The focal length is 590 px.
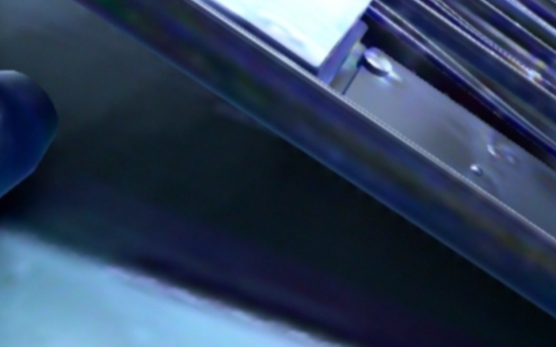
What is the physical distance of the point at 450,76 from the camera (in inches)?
6.71

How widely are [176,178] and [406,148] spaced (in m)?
0.071

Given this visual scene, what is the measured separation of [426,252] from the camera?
0.532 ft

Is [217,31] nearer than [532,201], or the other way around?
[217,31]

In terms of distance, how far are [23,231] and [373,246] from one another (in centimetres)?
8.7

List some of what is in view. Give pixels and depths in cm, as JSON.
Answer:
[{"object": "black housing", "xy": [275, 16], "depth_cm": 13.0}]

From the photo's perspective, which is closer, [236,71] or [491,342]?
[236,71]

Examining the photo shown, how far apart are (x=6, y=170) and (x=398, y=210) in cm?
8.4

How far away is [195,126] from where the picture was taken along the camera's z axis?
0.600 feet

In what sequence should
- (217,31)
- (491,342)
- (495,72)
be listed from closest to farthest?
(217,31)
(491,342)
(495,72)

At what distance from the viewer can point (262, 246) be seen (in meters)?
0.148

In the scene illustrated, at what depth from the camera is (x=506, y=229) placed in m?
0.117

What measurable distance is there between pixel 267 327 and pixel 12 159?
0.214ft

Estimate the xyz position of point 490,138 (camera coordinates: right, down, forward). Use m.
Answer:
(0.061, -0.010, 0.166)

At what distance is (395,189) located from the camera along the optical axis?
0.121 m

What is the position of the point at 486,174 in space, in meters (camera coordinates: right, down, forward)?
(0.055, 0.000, 0.152)

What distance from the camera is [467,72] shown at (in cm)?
17.1

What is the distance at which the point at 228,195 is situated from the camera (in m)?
0.161
